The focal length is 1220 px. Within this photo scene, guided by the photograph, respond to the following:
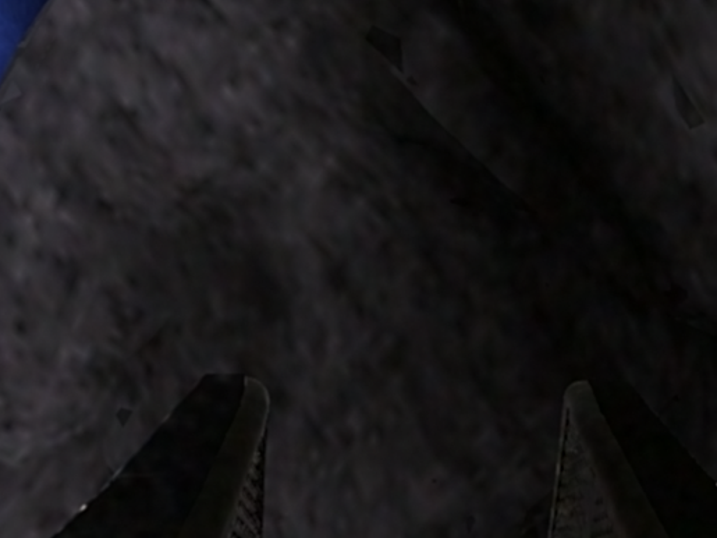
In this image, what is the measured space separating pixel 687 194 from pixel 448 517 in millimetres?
51

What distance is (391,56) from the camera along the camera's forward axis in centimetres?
13.9

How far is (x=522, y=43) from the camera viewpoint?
14.1 cm

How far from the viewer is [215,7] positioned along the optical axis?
0.142 m

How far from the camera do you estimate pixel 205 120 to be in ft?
0.478

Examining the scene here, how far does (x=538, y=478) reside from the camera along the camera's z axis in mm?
159

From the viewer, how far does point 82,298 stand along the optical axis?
0.152m

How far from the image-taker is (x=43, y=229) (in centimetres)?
15.1

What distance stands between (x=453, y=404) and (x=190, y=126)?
0.152ft

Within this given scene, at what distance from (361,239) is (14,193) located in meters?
0.042

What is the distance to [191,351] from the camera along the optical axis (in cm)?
15.4

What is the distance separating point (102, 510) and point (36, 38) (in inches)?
2.80

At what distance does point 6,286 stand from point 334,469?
4.6 cm

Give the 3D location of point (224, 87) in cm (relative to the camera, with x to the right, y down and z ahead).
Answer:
(-1.6, -2.2, 14.4)

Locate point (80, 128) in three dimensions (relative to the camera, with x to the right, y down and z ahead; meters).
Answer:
(-0.033, -0.017, 0.148)

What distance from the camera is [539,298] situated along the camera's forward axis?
0.147 m

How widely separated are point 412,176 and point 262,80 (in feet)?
0.070

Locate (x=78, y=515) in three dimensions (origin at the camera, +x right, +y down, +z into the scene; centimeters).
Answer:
(-2.1, 1.8, 9.4)
